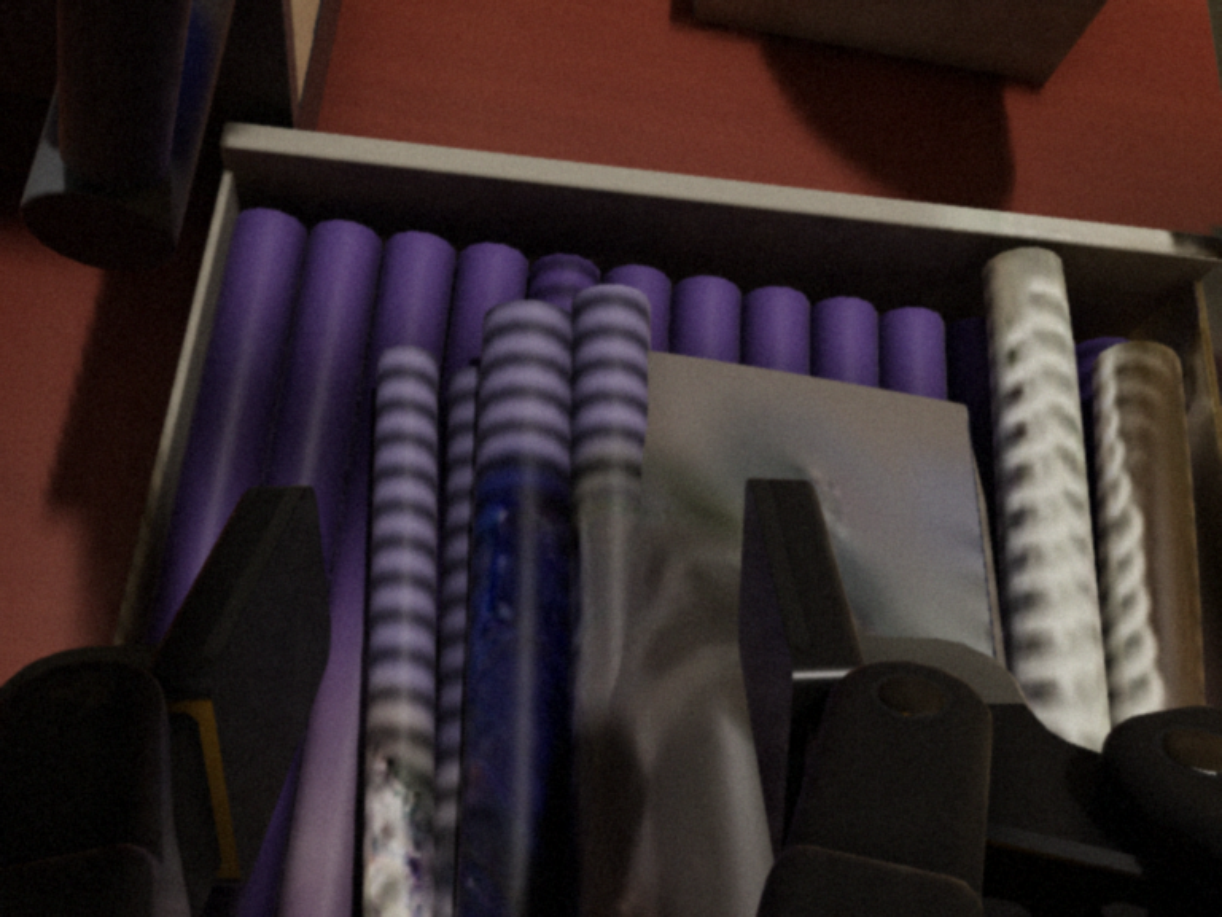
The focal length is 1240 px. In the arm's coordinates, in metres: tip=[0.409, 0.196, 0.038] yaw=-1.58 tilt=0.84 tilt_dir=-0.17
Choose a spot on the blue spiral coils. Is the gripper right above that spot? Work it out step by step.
Blue spiral coils: pixel (560, 500)
Spot straight below the gripper: (489, 665)
Error right in the image ≈ 0.011 m
Error up in the image ≈ 0.028 m
Image right, in the arm's axes = (cos(yaw), sin(yaw)) = (cos(-1.58), sin(-1.58)) = (-0.009, -1.000)
Image up, in the arm's axes = (-sin(yaw), cos(yaw)) = (1.000, -0.009)
Move = error right · image right + error up · image up = 0.011 · (-0.009, -1.000) + 0.028 · (1.000, -0.009) = (0.028, -0.011) m
New position = tip + move = (0.409, 0.196) + (0.028, -0.011) = (0.437, 0.185) m
Distance to move = √(0.028² + (-0.011)²) = 0.030 m
Lined up (within 0.02 m)? 0.030 ≥ 0.02, so no
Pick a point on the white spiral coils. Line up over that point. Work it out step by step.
White spiral coils: pixel (1138, 495)
Spot straight below the gripper: (489, 665)
Error right in the image ≈ 0.117 m
Error up in the image ≈ 0.035 m
Image right, in the arm's axes = (cos(yaw), sin(yaw)) = (cos(-1.58), sin(-1.58)) = (-0.009, -1.000)
Image up, in the arm's axes = (-sin(yaw), cos(yaw)) = (1.000, -0.009)
Move = error right · image right + error up · image up = 0.117 · (-0.009, -1.000) + 0.035 · (1.000, -0.009) = (0.034, -0.117) m
New position = tip + move = (0.409, 0.196) + (0.034, -0.117) = (0.443, 0.079) m
Distance to move = √(0.034² + (-0.117)²) = 0.122 m
Already lined up (within 0.02 m)? 0.122 ≥ 0.02, so no
